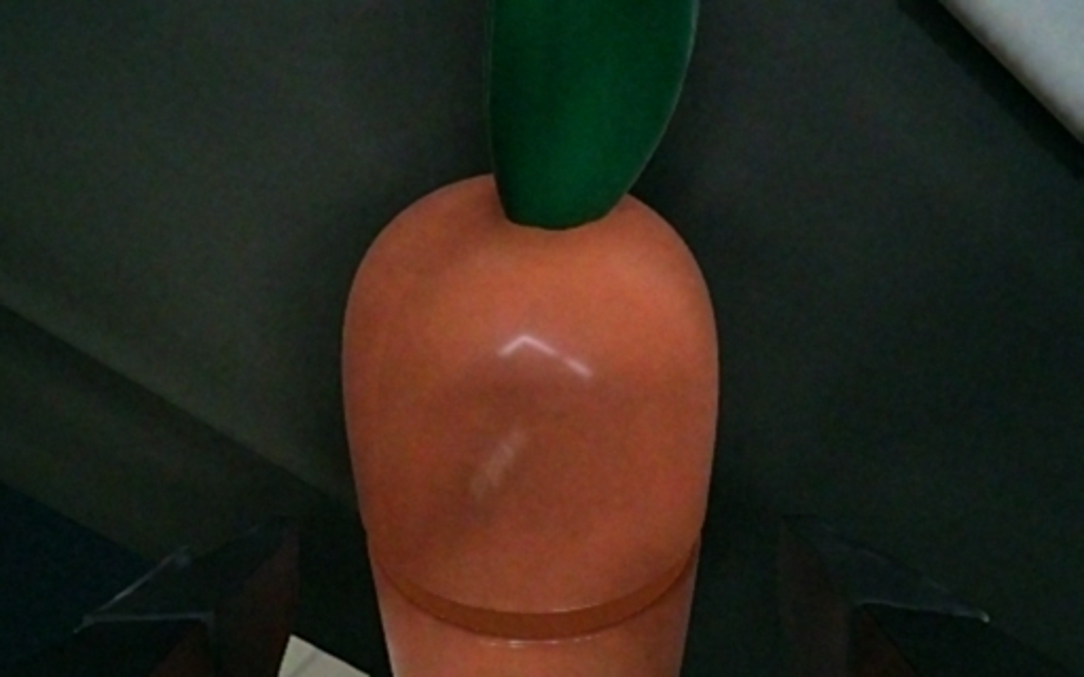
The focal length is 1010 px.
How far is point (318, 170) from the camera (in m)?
0.117
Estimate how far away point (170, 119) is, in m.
0.114
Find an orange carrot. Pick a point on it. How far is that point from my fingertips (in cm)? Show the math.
Where the fingertips would meet: at (538, 528), depth: about 13.1 cm
Orange carrot: at (553, 432), depth: about 8.9 cm
Ahead = object depth - fingertip depth = 8.9 - 13.1 = -4.2 cm
Right of the fingertips: about 0.2 cm
Down from the fingertips: about -1.6 cm
Total distance = sqrt(ahead^2 + right^2 + down^2) = sqrt((-4.2)^2 + 0.2^2 + (-1.6)^2) = 4.5 cm
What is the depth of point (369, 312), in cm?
9.4
